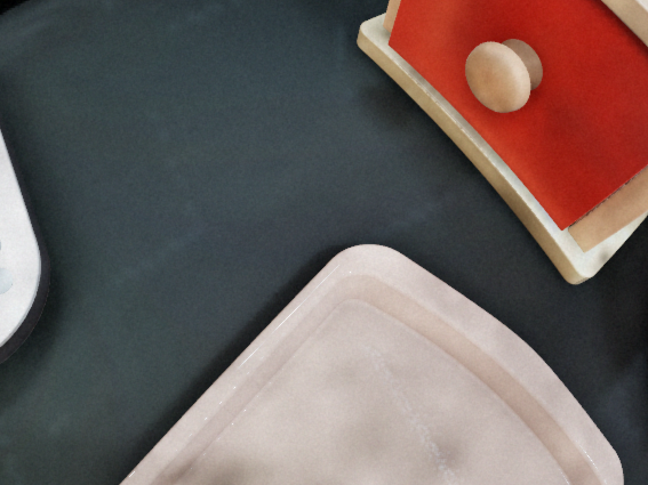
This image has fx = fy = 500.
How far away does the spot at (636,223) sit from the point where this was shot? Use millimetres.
~199 mm

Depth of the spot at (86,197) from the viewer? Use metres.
~0.181 m

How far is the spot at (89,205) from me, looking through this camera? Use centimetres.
~17.9 cm

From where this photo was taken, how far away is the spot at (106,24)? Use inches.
~8.6 in

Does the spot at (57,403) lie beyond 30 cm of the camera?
no

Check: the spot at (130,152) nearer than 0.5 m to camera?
yes

